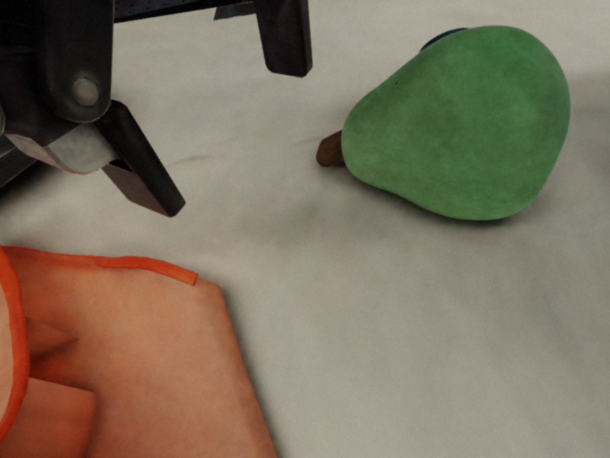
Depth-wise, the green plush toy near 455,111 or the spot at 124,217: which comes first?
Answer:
the green plush toy near 455,111
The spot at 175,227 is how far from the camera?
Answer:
~15.0 cm
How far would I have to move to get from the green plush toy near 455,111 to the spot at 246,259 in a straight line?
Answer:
~9.6 cm
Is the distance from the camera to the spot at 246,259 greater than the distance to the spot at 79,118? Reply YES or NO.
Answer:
YES
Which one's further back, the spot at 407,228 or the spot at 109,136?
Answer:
the spot at 407,228
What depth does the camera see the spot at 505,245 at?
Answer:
~12.5 cm
